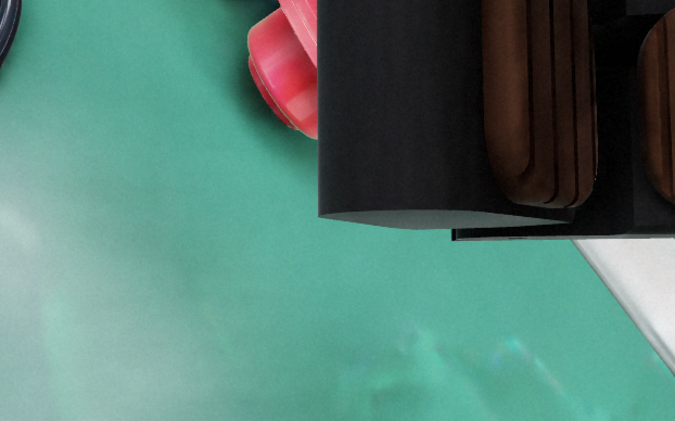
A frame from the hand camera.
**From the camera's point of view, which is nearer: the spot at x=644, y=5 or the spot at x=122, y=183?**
The spot at x=644, y=5.

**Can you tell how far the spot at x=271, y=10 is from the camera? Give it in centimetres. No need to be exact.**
25 centimeters.

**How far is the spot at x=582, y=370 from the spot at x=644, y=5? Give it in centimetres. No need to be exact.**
24 centimeters.

